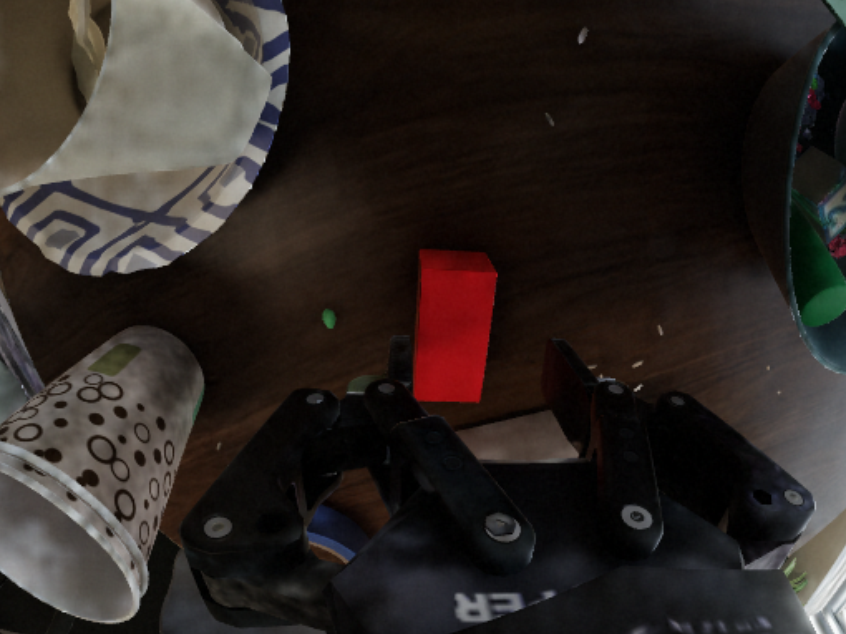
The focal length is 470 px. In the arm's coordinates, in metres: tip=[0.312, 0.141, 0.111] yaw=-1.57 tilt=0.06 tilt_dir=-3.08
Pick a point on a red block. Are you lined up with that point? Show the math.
Red block: at (460, 312)
Going straight down, the gripper lands at: (470, 336)
Gap right in the image ≈ -0.005 m
Gap up in the image ≈ 0.010 m
Image right, in the arm's axes = (cos(yaw), sin(yaw)) = (cos(-1.57), sin(-1.57)) = (0.001, -1.000)
Image up, in the arm's axes = (-sin(yaw), cos(yaw)) = (1.000, 0.001)
Move = gap right · image right + gap up · image up = -0.005 · (0.001, -1.000) + 0.010 · (1.000, 0.001) = (0.010, 0.005) m
Target = tip + move = (0.312, 0.141) + (0.010, 0.005) = (0.322, 0.146) m
Length of the move = √(0.010² + 0.005²) = 0.011 m
Lined up (within 0.02 m)? 0.011 < 0.02, so yes
